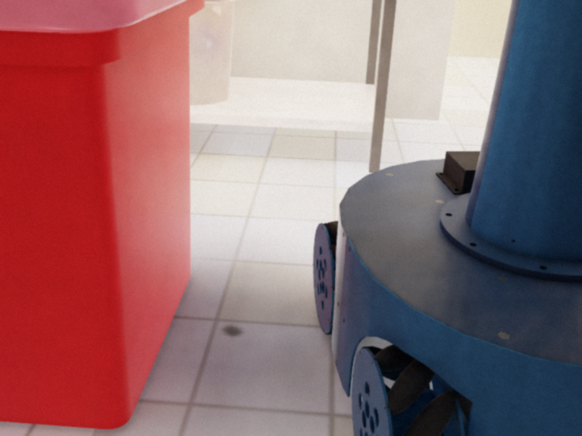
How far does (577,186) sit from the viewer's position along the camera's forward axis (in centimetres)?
69.2

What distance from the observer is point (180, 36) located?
3.056 ft

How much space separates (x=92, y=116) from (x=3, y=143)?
0.326 feet

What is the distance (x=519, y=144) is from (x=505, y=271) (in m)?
0.15

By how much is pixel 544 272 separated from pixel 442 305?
144mm

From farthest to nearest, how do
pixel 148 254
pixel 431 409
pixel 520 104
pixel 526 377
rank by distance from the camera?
pixel 148 254, pixel 520 104, pixel 431 409, pixel 526 377

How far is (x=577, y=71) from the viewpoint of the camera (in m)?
0.64

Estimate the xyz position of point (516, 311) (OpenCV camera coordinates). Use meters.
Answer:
(0.242, 0.100, 0.648)

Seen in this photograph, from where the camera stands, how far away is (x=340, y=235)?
830mm

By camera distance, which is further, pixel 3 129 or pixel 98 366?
pixel 98 366

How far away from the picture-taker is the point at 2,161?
0.64m

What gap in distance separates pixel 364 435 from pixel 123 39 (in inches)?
20.75

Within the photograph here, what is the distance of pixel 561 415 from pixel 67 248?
1.815 ft

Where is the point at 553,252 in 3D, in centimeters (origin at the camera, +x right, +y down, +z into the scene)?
(31.6, 4.1, 72.6)

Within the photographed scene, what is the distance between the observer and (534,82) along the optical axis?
67.3 centimetres

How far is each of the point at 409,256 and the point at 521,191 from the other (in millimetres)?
153

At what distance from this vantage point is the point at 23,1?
523mm

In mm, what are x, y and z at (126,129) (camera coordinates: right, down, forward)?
(-194, -104, 712)

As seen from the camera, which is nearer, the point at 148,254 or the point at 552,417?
the point at 552,417

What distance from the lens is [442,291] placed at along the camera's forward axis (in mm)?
678

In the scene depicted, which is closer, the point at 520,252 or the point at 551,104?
the point at 551,104

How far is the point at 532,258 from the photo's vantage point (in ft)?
2.40

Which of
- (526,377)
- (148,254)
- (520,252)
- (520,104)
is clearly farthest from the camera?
(148,254)
